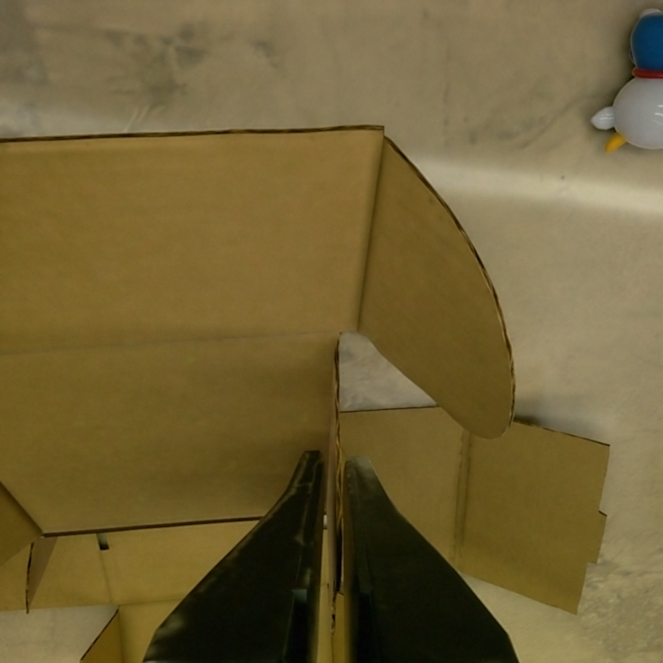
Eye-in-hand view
Point (536, 216) is how far from the camera?
Answer: 25.0 cm
Let me know the depth of point (415, 284).
Answer: 11.6 cm
Estimate the depth separation of point (598, 247) relative to point (20, 69).
Answer: 4.5 cm
depth check: point (32, 434) vs point (418, 631), which is farther
Answer: point (32, 434)
For this image, is point (295, 636) less than 7 cm away from the camera? (Y/N)
Answer: N
